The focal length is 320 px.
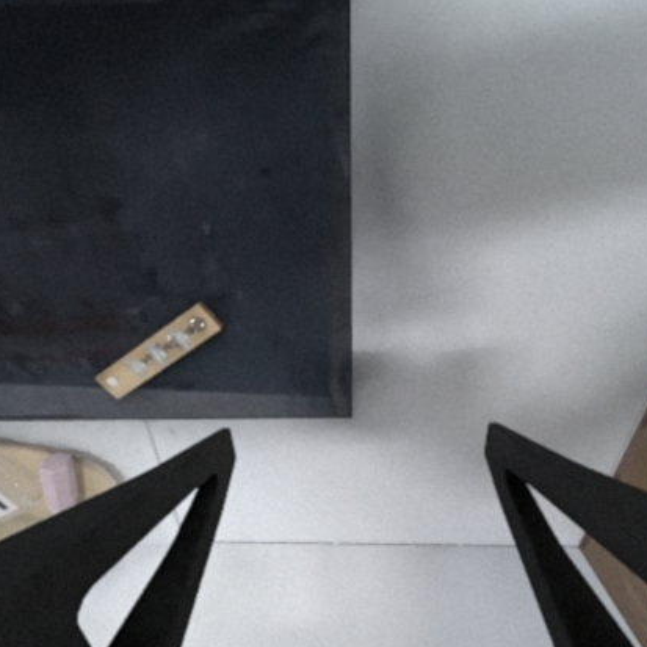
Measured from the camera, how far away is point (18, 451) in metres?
0.315

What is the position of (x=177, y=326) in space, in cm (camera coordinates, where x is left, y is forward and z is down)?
(10.4, 24.1, 0.2)

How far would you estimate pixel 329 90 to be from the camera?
183 millimetres

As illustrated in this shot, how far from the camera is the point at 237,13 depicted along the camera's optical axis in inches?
6.85

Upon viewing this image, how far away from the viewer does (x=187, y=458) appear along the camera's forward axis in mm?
88

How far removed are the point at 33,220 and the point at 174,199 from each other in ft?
0.325

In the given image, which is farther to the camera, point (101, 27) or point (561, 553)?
point (101, 27)

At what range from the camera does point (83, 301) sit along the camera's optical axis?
0.819ft

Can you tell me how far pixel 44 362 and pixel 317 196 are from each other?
0.842 feet

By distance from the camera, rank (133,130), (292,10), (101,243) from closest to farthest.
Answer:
(292,10) < (133,130) < (101,243)

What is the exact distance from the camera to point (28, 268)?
243mm

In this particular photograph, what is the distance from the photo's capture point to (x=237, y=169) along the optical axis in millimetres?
204

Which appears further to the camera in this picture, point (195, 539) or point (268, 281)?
point (268, 281)

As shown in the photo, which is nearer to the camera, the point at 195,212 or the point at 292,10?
the point at 292,10

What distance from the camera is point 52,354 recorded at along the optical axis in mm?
271

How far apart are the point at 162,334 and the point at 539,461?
0.792ft

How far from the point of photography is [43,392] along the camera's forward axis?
0.942 feet

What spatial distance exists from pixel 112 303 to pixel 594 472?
28.5cm

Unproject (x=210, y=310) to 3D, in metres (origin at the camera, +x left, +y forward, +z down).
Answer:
(0.081, 0.244, -0.010)

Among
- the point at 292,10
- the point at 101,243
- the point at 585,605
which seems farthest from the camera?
the point at 101,243

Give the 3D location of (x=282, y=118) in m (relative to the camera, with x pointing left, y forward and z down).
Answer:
(0.022, 0.191, -0.121)

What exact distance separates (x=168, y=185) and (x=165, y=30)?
0.258 feet

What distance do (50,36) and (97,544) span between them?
0.849 feet
